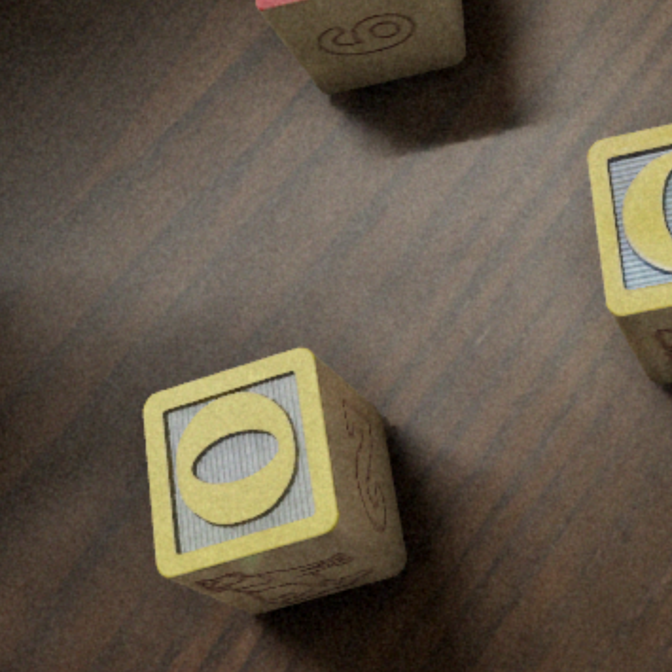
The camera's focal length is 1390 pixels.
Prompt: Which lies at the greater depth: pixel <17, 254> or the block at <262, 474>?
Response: Pixel <17, 254>

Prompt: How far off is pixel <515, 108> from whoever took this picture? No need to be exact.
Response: Around 25 cm

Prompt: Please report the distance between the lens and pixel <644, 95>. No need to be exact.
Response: Around 24 cm

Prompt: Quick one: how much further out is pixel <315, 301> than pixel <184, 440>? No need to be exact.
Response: Around 4 cm

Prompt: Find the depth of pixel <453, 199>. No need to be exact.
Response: Around 25 cm

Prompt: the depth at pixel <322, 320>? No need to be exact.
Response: Around 25 cm

